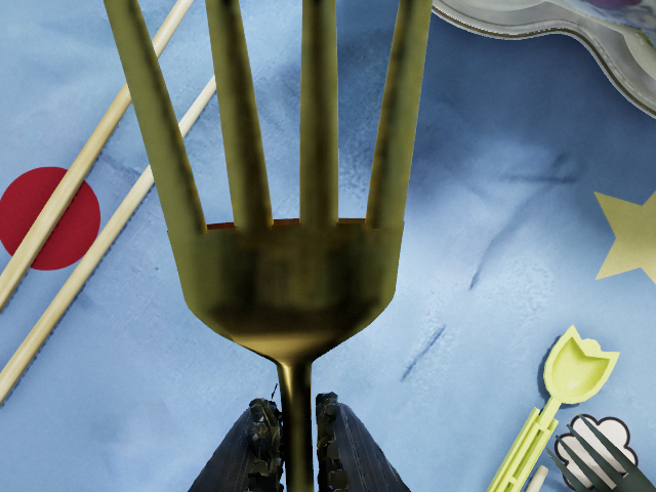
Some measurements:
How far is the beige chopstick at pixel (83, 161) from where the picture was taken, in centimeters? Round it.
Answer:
27 cm.
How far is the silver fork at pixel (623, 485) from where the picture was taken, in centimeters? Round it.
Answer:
26 cm.
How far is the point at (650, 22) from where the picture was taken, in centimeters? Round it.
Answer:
22 cm.
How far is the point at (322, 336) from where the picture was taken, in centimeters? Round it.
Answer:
8 cm.
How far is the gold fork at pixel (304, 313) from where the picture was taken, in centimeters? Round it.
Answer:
8 cm.
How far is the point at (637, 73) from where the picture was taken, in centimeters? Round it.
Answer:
27 cm.
